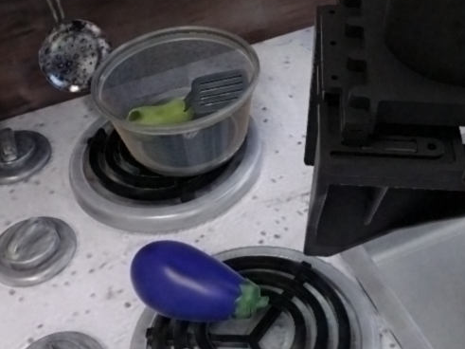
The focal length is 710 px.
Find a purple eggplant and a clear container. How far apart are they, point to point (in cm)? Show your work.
Purple eggplant: pixel (188, 284), depth ≈ 35.1 cm
Clear container: pixel (203, 141), depth ≈ 42.6 cm
Difference in the image plane ≈ 7.3 cm
Depth difference = 42.6 - 35.1 = 7.5 cm
Total distance = sqrt(difference in the image plane^2 + depth difference^2) = sqrt(7.3^2 + 7.5^2) = 10.5 cm
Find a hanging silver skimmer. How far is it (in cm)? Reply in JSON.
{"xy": [60, 33], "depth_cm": 45.8}
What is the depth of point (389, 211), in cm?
28.6
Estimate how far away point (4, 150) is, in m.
0.491
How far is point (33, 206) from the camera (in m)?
0.476
